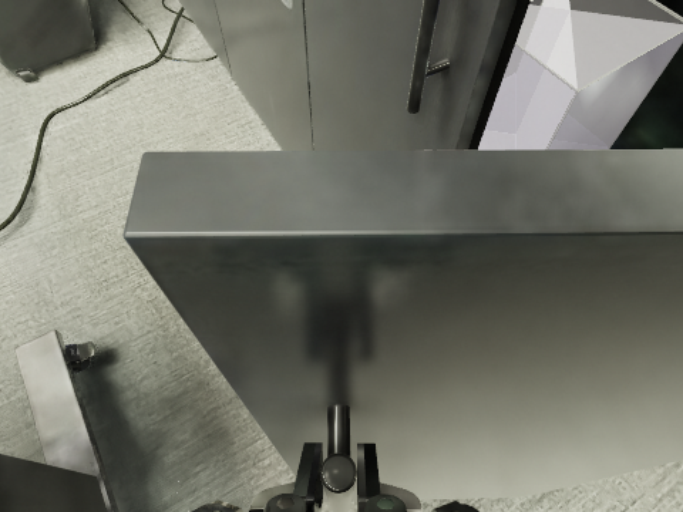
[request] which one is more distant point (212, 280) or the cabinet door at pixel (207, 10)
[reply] The cabinet door at pixel (207, 10).
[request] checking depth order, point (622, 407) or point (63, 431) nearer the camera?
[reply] Point (622, 407).
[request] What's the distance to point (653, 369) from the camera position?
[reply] 16.5 centimetres.
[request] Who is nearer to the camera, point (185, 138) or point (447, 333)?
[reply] Point (447, 333).
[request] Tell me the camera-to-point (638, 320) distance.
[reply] 12.7 centimetres.
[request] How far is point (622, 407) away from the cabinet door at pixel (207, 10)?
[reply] 113.8 centimetres.
